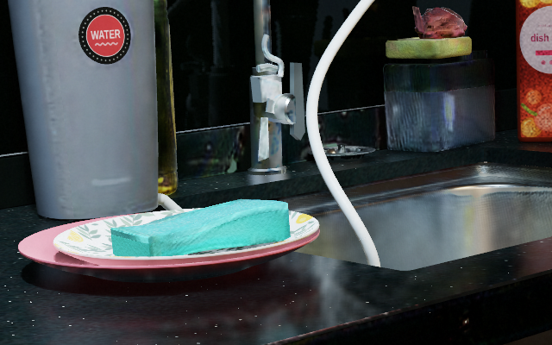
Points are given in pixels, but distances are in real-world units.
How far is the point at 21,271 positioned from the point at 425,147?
27.41 inches

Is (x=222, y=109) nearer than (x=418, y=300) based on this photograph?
No

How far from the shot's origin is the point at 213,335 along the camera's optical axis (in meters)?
0.815

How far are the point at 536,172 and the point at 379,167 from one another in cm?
19.4

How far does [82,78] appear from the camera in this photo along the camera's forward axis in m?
1.217

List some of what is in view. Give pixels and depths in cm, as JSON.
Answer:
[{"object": "white hose", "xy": [368, 242], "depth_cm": 124.1}, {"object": "yellow sponge", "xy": [429, 47], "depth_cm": 158.3}, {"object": "dark rectangular container", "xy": [404, 110], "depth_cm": 162.5}]

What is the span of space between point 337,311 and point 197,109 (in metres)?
0.665

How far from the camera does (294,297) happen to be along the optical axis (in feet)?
2.959

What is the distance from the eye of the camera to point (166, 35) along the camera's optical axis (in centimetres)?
135.1

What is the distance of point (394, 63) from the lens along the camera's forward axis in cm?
163.6

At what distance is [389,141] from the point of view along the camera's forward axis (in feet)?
5.405

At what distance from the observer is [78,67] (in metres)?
1.215

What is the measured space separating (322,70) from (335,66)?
27.7cm

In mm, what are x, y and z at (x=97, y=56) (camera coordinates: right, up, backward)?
(-159, 103, -1218)

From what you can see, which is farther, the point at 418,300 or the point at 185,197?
the point at 185,197

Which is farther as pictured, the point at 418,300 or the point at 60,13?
the point at 60,13

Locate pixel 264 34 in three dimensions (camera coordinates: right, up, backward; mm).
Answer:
(-12, 147, -1460)

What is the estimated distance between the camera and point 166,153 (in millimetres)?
1359
